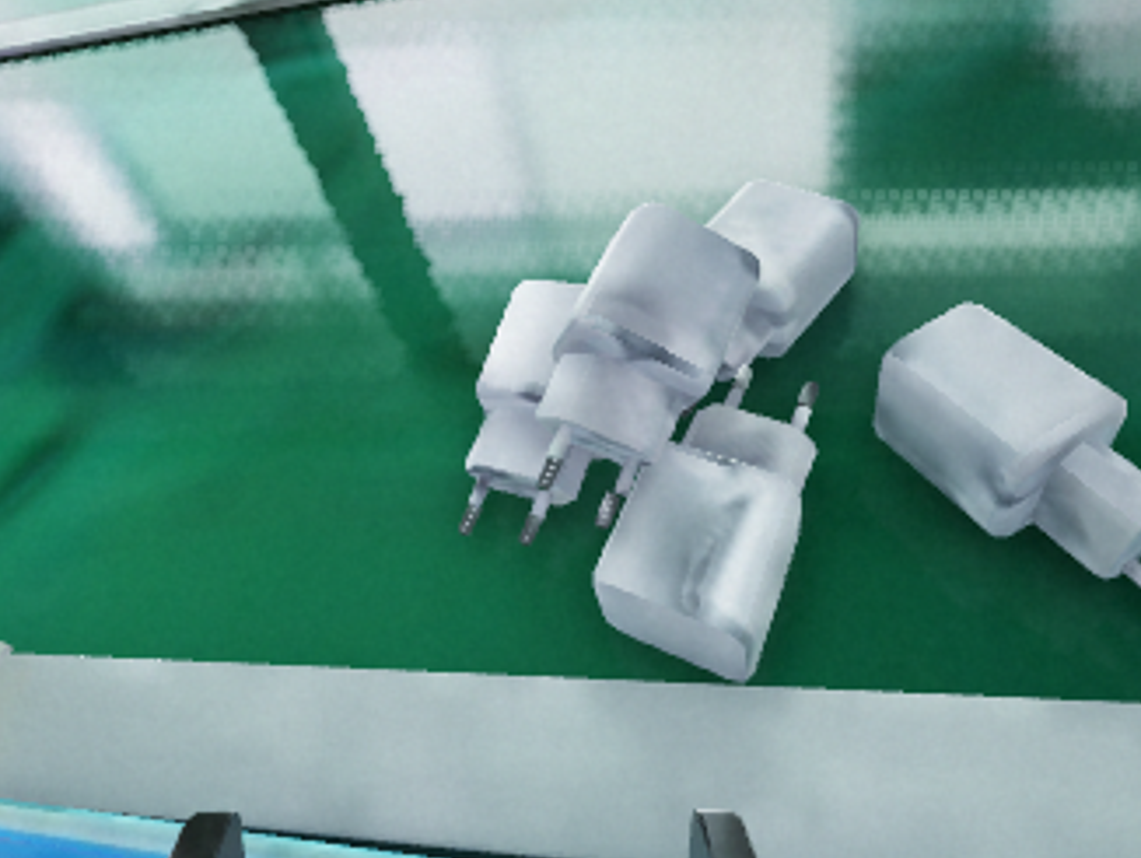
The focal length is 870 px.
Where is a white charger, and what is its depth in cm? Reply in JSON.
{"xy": [687, 295], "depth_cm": 21.9}
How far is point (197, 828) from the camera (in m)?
0.108
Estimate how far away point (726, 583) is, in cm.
19.3
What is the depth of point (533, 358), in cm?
24.7
